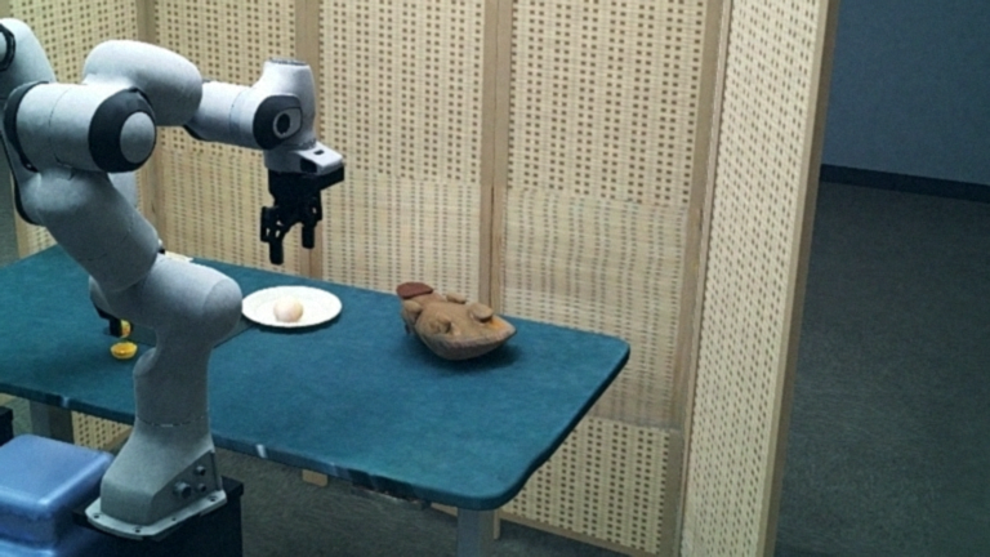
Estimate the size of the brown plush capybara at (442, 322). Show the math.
Actual span ~ 20.2 cm
Edge pixels: (402, 305), (498, 345)
Apparent span = sqrt((498 - 402)**2 + (345 - 305)**2) = 104 px
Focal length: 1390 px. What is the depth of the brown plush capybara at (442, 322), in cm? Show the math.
Depth = focal length * actual span / apparent span = 1390 * 20.2 / 104 = 270.0 cm
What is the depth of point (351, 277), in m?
3.422
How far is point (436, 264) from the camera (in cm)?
329.1
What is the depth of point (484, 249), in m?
3.210
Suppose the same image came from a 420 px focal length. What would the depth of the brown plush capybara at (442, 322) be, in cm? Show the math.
Depth = focal length * actual span / apparent span = 420 * 20.2 / 104 = 81.6 cm
